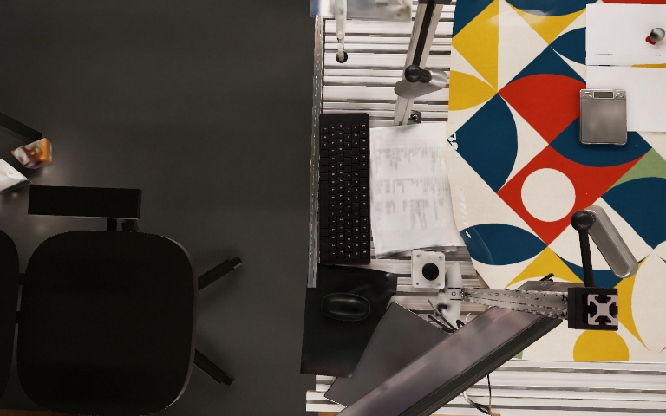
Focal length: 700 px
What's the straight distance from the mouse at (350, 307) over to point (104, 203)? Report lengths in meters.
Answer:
0.63
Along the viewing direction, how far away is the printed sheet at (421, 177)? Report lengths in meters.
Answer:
1.59
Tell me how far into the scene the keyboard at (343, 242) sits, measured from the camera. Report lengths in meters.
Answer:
1.57
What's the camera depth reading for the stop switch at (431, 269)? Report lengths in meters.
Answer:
1.48
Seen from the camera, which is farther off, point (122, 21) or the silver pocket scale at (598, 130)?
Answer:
point (122, 21)
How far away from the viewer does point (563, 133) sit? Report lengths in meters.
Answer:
1.61
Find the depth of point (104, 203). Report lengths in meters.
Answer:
1.66
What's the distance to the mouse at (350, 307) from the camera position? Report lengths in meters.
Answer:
1.53
